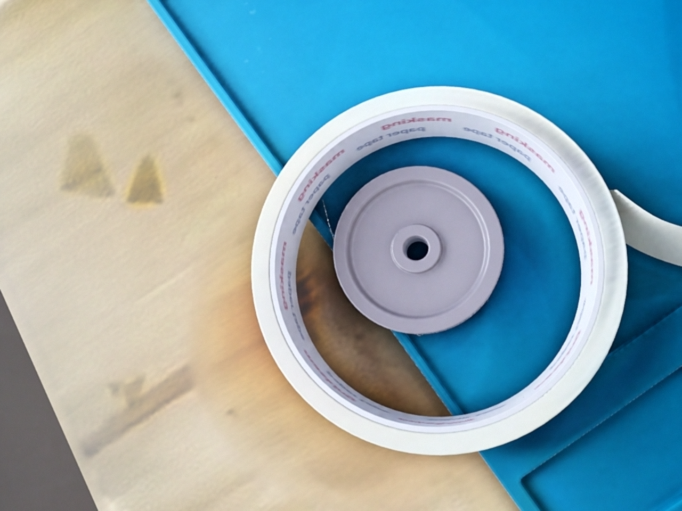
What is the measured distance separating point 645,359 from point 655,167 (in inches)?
2.14

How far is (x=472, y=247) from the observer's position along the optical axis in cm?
16.7

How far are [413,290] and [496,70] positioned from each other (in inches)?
2.90

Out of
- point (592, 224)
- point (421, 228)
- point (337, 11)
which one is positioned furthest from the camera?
point (337, 11)

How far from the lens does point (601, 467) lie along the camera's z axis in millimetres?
162

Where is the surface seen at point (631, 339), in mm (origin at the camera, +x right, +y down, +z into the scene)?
(80, 23, 165)

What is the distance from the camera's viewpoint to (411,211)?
6.79 inches

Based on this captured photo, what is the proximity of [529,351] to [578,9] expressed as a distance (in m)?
0.104

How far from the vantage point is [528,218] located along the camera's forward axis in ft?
0.576

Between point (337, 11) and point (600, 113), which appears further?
point (337, 11)

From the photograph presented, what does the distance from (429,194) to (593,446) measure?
0.271 feet

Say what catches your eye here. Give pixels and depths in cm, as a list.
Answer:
- white tape roll (287, 220): 16.8 cm

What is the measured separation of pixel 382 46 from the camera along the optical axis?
0.192 metres

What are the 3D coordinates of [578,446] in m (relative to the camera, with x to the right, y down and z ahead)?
(0.065, 0.052, 0.164)

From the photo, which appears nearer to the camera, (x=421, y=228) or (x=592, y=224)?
(x=592, y=224)

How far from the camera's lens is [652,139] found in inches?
6.78

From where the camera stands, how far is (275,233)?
16.4 cm

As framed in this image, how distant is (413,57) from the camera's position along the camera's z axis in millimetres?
190
